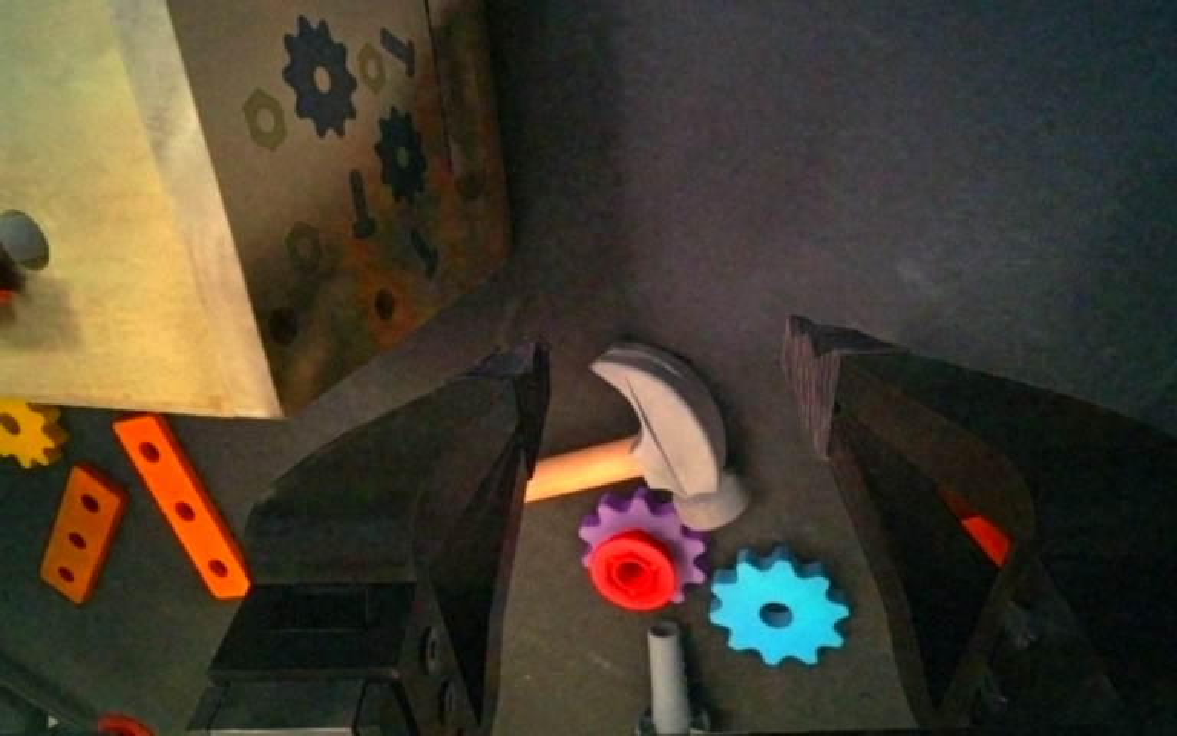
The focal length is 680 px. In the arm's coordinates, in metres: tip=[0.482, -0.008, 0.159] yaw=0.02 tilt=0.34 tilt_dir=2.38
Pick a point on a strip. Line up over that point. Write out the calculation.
Strip: pixel (80, 512)
Going straight down, the gripper lands at: (712, 241)
Error right in the picture: about -0.344 m
Error up in the picture: about -0.152 m
Picture right, in the arm's axes = (cos(yaw), sin(yaw)) = (cos(0.02), sin(0.02)) = (1.000, 0.020)
Picture up, in the arm's axes = (-sin(yaw), cos(yaw)) = (-0.020, 1.000)
Move = error right * picture right + error up * picture up = -0.344 * (1.000, 0.020) + (-0.152) * (-0.020, 1.000) = (-0.341, -0.159) m
Target = tip + move = (0.482, -0.008) + (-0.341, -0.159) = (0.141, -0.167) m
Distance to move = sqrt((-0.341)^2 + (-0.159)^2) = 0.376 m
Lined up before the move (within 0.02 m)? 0.376 >= 0.02, so no
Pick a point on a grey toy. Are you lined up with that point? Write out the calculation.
Grey toy: pixel (672, 681)
Going straight down, the gripper lands at: (712, 241)
Error right in the picture: about -0.013 m
Error up in the picture: about -0.185 m
Picture right, in the arm's axes = (cos(yaw), sin(yaw)) = (cos(0.02), sin(0.02)) = (1.000, 0.020)
Picture up, in the arm's axes = (-sin(yaw), cos(yaw)) = (-0.020, 1.000)
Move = error right * picture right + error up * picture up = -0.013 * (1.000, 0.020) + (-0.185) * (-0.020, 1.000) = (-0.009, -0.185) m
Target = tip + move = (0.482, -0.008) + (-0.009, -0.185) = (0.473, -0.193) m
Distance to move = sqrt((-0.009)^2 + (-0.185)^2) = 0.185 m
Lined up (within 0.02 m)? 0.185 >= 0.02, so no
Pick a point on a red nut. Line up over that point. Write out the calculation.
Red nut: pixel (612, 569)
Going straight down, the gripper lands at: (712, 241)
Error right in the picture: about -0.036 m
Error up in the picture: about -0.126 m
Picture right, in the arm's axes = (cos(yaw), sin(yaw)) = (cos(0.02), sin(0.02)) = (1.000, 0.020)
Picture up, in the arm's axes = (-sin(yaw), cos(yaw)) = (-0.020, 1.000)
Move = error right * picture right + error up * picture up = -0.036 * (1.000, 0.020) + (-0.126) * (-0.020, 1.000) = (-0.033, -0.127) m
Target = tip + move = (0.482, -0.008) + (-0.033, -0.127) = (0.449, -0.135) m
Distance to move = sqrt((-0.033)^2 + (-0.127)^2) = 0.131 m
Lined up before the move (within 0.02 m)? 0.131 >= 0.02, so no
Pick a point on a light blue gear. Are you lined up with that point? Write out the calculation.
Light blue gear: pixel (796, 635)
Going straight down, the gripper lands at: (712, 241)
Error right in the picture: about 0.036 m
Error up in the picture: about -0.157 m
Picture right, in the arm's axes = (cos(yaw), sin(yaw)) = (cos(0.02), sin(0.02)) = (1.000, 0.020)
Picture up, in the arm's axes = (-sin(yaw), cos(yaw)) = (-0.020, 1.000)
Move = error right * picture right + error up * picture up = 0.036 * (1.000, 0.020) + (-0.157) * (-0.020, 1.000) = (0.039, -0.156) m
Target = tip + move = (0.482, -0.008) + (0.039, -0.156) = (0.521, -0.164) m
Distance to move = sqrt(0.039^2 + (-0.156)^2) = 0.161 m
Lined up (within 0.02 m)? 0.161 >= 0.02, so no
